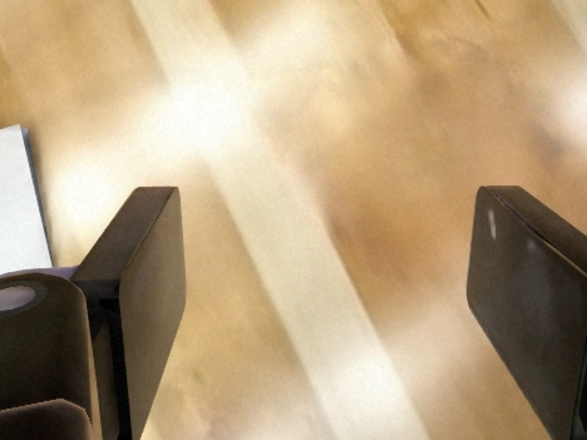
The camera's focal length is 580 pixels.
Input: camera to pixel (339, 156) distance pls
Use m. Number only.
Output: 0.199
Input: How far off is pixel (161, 144) from whoever took this picture? Use m. Number only.
Output: 0.204
Input: Give me the direct distance from pixel (260, 331) to pixel (111, 208). Use m. Number only.
Output: 0.067
